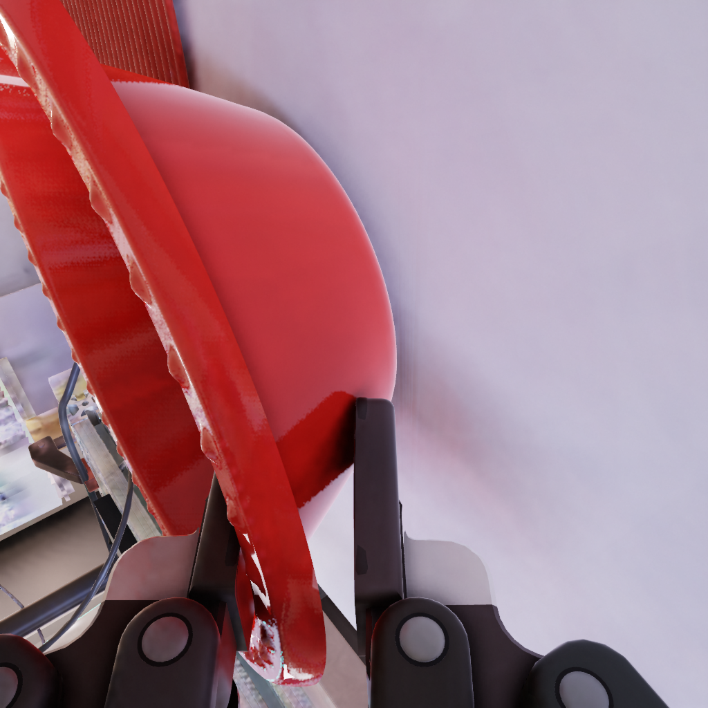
[request] Is the spot at pixel 467,37 in front of the spot at pixel 232,95, as seen from the camera?
[reply] Yes.
[request] Compared with the spot at pixel 45,681, is the spot at pixel 357,23 closer to the camera?
[reply] No.
[request] Is it the case that the spot at pixel 341,202 is closer to the camera than the spot at pixel 662,400?
[reply] No.
[request] Tell me how far it is between the spot at pixel 232,95 and the spot at pixel 45,681.
[reply] Approx. 131 mm.
[request] How much is the distance from the spot at pixel 467,37 to the spot at pixel 341,202?
[reply] Approx. 35 mm.
[request] How far does the spot at pixel 419,687 lie from the point of view of this shot?
[reply] Approx. 73 mm.
